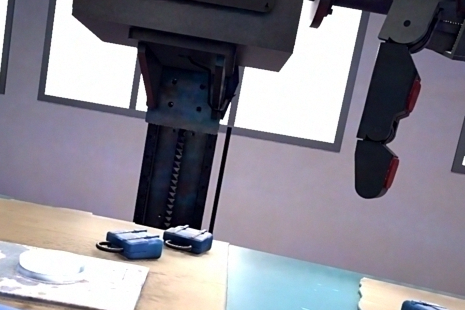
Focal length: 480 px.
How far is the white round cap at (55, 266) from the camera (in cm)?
30.4
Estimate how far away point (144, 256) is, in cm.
40.2
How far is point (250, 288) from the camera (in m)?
0.391
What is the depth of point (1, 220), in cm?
45.9
